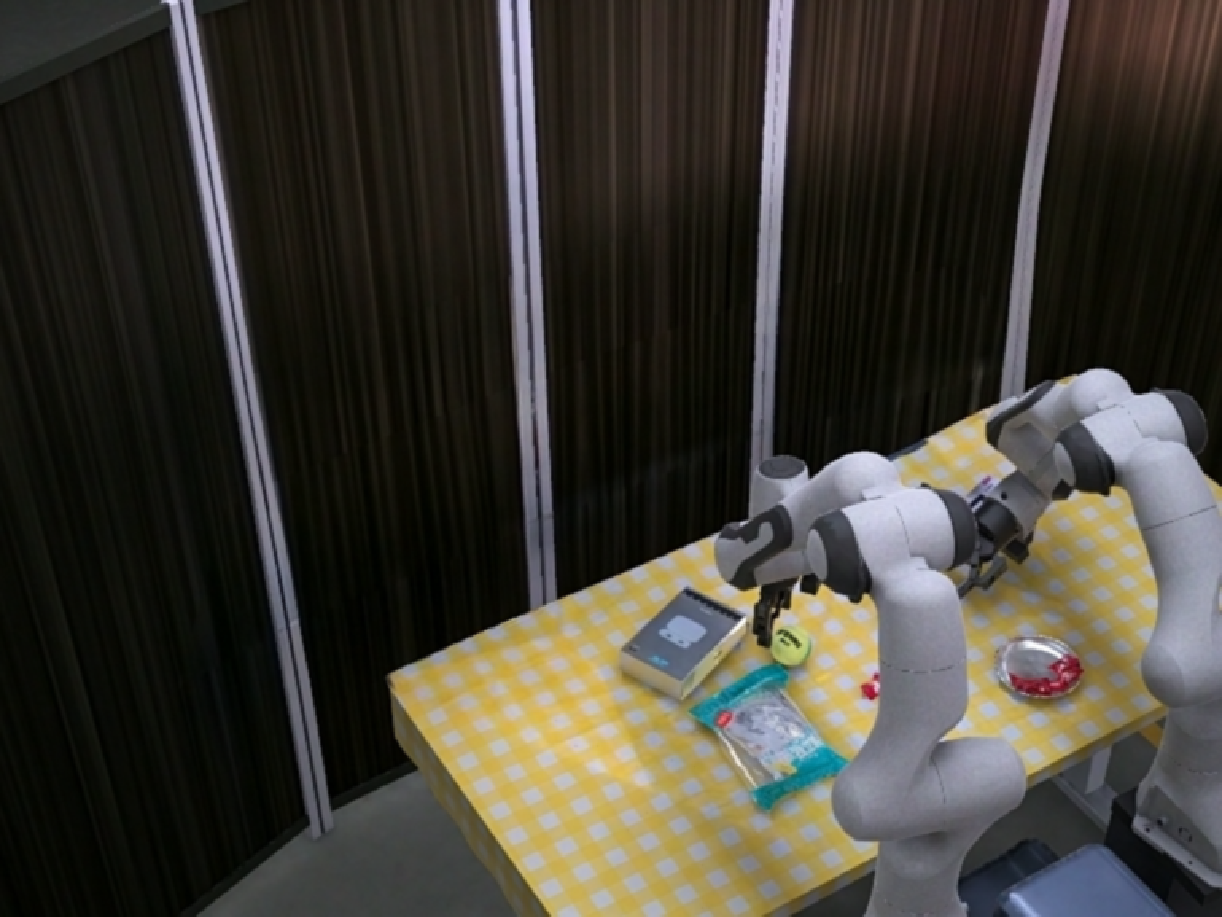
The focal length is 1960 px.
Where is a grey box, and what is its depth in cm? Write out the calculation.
Location: (696, 637)
Edges: (655, 615), (711, 670)
Size in the image = sqrt((711 - 655)^2 + (670 - 615)^2) = 78 px
Physical size ≈ 12.9 cm
Distance = focal length * physical size / size in the image = 1960 * 12.9 / 78 = 324.2 cm
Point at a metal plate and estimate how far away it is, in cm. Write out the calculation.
Location: (1022, 656)
Edges: (996, 668), (1072, 650)
Size in the image = sqrt((1072 - 996)^2 + (668 - 650)^2) = 78 px
Physical size ≈ 13.0 cm
Distance = focal length * physical size / size in the image = 1960 * 13.0 / 78 = 326.7 cm
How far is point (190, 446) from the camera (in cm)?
309.3
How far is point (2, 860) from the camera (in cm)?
317.5
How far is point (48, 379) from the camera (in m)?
2.81
